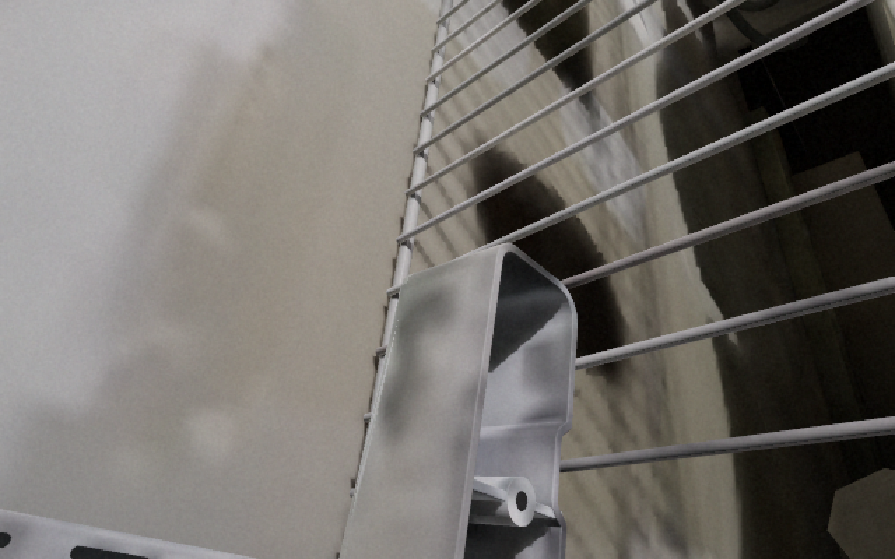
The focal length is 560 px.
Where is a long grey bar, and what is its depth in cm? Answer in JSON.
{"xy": [445, 467], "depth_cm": 10.9}
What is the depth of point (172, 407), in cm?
17.3
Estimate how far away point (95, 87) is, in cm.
18.7
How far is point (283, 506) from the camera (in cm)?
18.9
